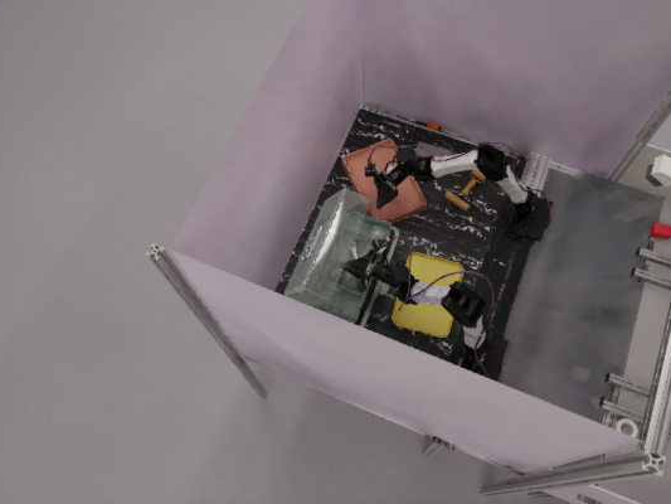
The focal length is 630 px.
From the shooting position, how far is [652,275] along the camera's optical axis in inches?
92.43

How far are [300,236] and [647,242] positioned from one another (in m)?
1.369

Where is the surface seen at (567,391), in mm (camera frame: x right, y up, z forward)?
(828, -496, 2226)

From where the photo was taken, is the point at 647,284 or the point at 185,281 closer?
the point at 185,281

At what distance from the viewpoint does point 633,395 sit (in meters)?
2.211

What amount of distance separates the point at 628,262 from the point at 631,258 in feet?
0.065

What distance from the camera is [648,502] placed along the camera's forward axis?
2075 mm

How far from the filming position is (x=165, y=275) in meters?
1.514

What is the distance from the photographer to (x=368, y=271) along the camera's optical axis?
6.866 feet

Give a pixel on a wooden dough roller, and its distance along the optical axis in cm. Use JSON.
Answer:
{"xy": [477, 175], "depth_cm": 254.3}

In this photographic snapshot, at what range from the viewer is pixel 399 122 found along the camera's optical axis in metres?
2.687

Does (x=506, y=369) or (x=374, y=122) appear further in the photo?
(x=374, y=122)

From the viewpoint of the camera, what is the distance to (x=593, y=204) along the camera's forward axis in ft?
8.210

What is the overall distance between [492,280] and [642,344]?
1.909 ft

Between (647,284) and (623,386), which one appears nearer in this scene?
(623,386)

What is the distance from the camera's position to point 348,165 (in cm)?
259.1

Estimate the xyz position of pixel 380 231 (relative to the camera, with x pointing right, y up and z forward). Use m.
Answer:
(0.169, 0.078, 2.332)

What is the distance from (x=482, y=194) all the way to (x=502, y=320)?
0.531m
